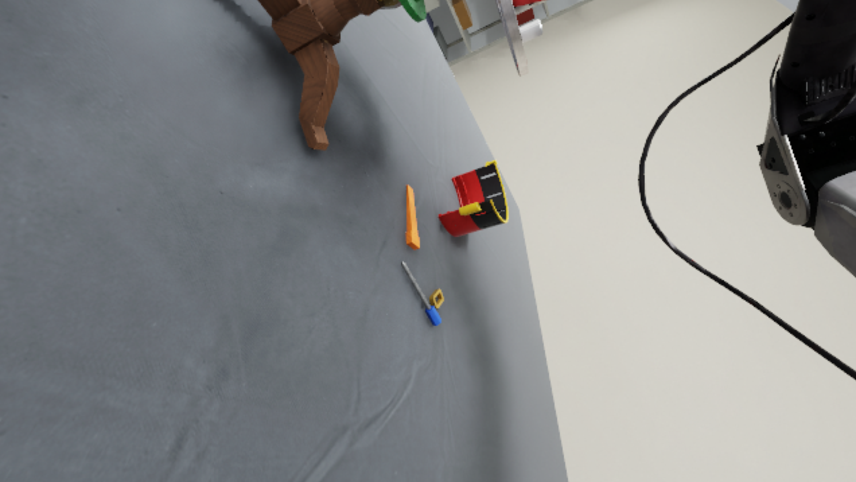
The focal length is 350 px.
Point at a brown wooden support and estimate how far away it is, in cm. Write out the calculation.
Location: (312, 120)
Endpoints: (315, 40), (322, 150)
Apparent size = √((322 - 315)² + (150 - 40)²) = 110 px
Real size ≈ 8.4 cm
Distance from the camera = focal length × real size / apparent size = 350 × 8.4 / 110 = 26.7 cm
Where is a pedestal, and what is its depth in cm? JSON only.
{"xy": [288, 15], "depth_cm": 26.3}
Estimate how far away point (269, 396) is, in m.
0.20
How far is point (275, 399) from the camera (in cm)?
20.5
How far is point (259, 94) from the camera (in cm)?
26.1
